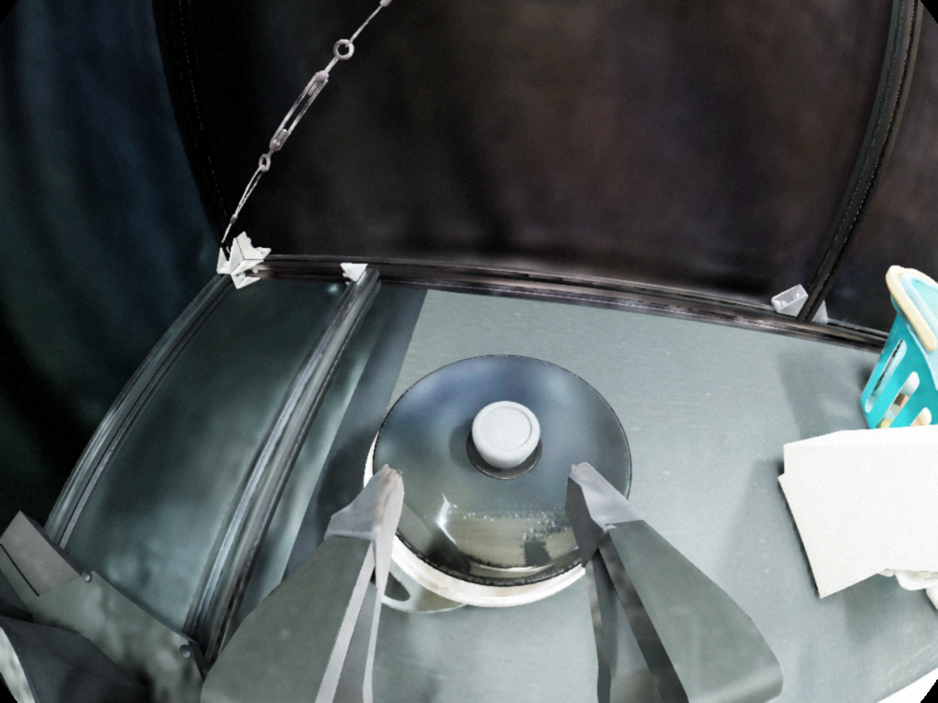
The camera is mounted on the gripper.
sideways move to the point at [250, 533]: left: 0.12 m
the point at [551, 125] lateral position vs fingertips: right: 0.06 m
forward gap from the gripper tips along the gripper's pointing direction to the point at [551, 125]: 0.24 m
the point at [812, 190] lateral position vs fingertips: right: 0.29 m
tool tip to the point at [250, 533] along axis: 0.01 m
